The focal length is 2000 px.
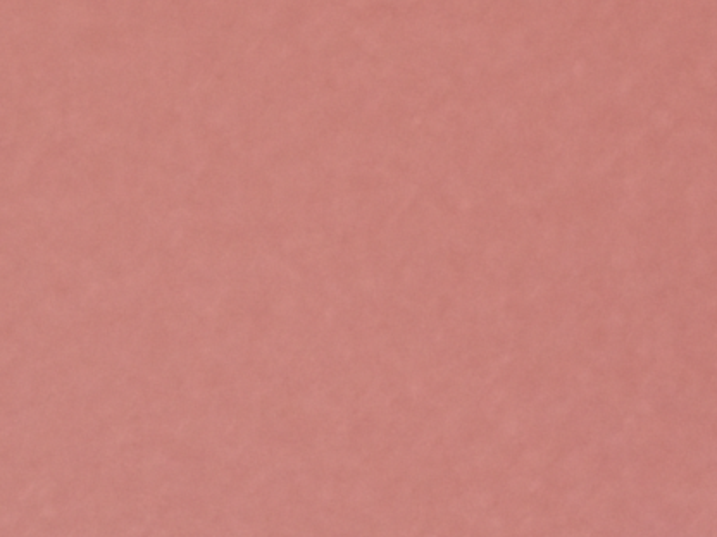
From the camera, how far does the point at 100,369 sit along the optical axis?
0.261m

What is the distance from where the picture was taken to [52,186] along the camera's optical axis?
253 mm

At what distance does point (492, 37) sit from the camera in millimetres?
252

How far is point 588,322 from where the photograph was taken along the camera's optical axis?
265 millimetres

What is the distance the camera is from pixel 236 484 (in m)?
0.268

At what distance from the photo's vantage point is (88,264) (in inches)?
10.10

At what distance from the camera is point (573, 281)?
263 mm

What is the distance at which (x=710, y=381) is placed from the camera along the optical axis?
0.885 feet

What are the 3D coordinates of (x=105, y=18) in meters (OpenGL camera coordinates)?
(-0.031, 0.030, -0.247)

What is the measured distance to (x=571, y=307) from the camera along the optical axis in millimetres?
265

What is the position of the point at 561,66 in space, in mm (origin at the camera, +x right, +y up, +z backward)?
(25, 25, -254)
